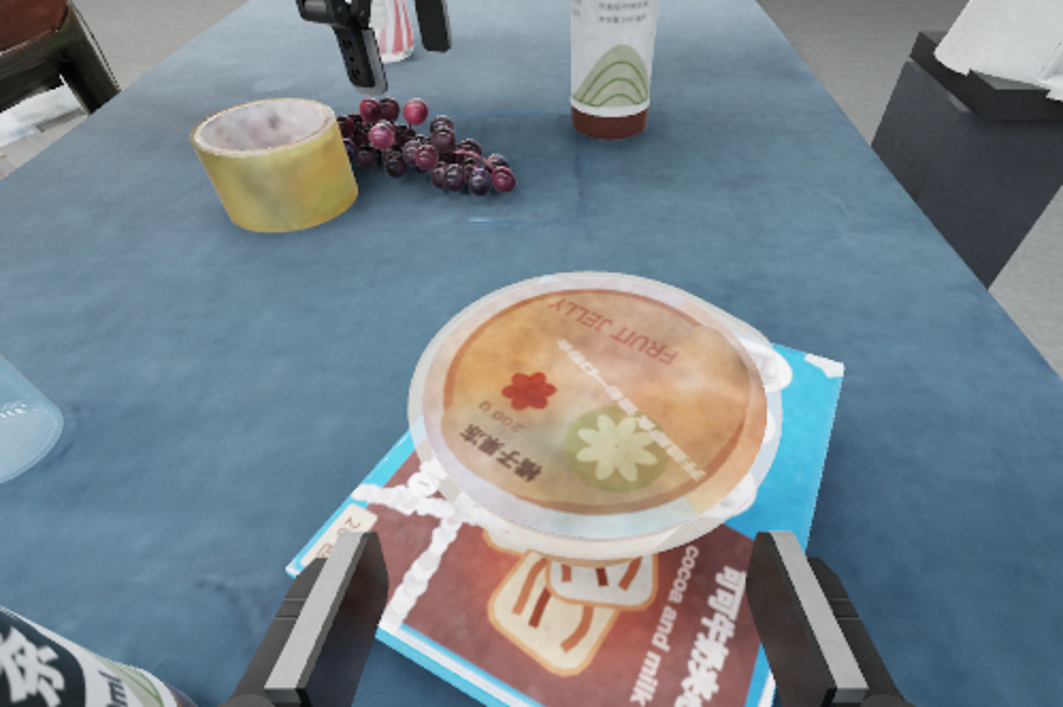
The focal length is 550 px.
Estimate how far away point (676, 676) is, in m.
0.142
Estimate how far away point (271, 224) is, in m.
0.367
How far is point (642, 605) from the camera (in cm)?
15.4
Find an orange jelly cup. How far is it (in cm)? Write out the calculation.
Pixel: (648, 395)
Opposite edges: (430, 340), (758, 489)
Size in the image = √((758 − 430)² + (489 − 340)²) = 360 px
True size ≈ 8.9 cm
Depth = focal length × true size ÷ size in the image = 550 × 8.9 ÷ 360 = 13.6 cm
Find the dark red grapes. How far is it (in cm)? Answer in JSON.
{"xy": [386, 137], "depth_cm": 40.0}
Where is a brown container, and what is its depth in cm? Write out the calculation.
Pixel: (614, 67)
Opposite edges: (571, 70), (651, 70)
Size in the image = 651 − 571 = 80 px
True size ≈ 6.4 cm
Depth = focal length × true size ÷ size in the image = 550 × 6.4 ÷ 80 = 44.0 cm
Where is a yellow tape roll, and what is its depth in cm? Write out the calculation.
Pixel: (258, 169)
Opposite edges: (213, 186), (342, 143)
Size in the image = √((342 − 213)² + (186 − 143)²) = 136 px
True size ≈ 8.6 cm
Depth = focal length × true size ÷ size in the image = 550 × 8.6 ÷ 136 = 34.8 cm
